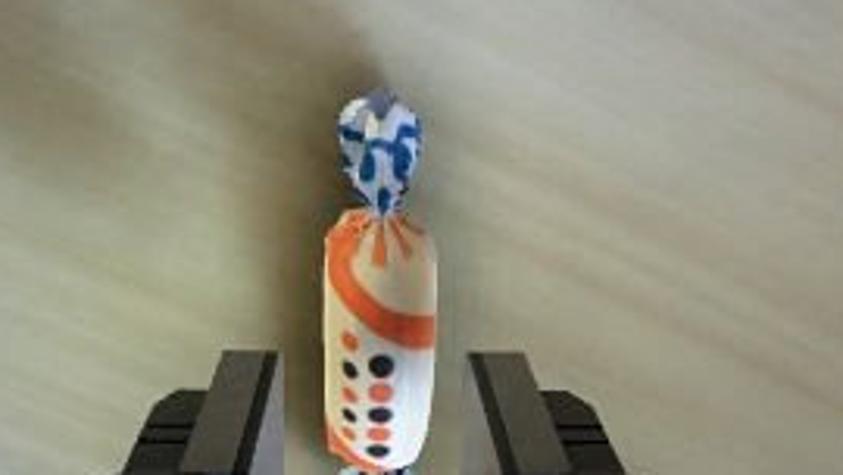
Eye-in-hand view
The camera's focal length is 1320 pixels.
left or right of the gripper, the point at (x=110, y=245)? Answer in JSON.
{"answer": "left"}
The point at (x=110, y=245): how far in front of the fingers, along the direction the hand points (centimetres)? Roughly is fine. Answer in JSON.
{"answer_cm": 3}
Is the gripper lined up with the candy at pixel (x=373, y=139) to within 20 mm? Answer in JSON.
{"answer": false}
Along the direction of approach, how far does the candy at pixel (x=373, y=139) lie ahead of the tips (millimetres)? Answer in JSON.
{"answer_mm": 8}
